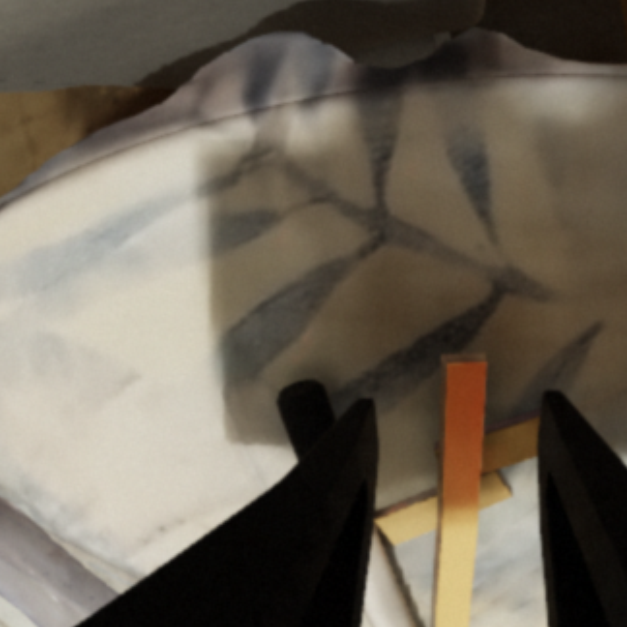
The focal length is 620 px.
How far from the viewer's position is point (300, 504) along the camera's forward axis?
76 mm

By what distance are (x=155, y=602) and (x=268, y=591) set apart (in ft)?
0.038

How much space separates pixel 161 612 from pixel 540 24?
2.148ft

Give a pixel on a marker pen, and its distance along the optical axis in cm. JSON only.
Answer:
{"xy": [384, 595], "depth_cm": 15.2}

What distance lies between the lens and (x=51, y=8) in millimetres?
123

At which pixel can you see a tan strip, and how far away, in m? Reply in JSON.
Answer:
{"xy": [465, 482], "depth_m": 0.138}

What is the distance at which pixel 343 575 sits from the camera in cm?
9.7

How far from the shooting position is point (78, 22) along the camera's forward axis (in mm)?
140

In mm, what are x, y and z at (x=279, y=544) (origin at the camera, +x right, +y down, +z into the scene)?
(-5, 26, 67)

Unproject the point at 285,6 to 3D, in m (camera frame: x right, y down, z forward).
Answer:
(-0.013, -0.094, 0.178)

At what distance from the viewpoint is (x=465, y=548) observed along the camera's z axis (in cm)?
14.7

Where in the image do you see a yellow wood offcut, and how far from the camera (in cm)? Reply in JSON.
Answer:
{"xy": [397, 529], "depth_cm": 15.3}

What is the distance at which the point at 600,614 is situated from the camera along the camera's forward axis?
0.082 metres

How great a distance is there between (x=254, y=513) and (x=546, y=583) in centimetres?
5.4

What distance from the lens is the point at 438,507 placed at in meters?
0.147

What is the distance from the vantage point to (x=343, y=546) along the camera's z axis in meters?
0.100
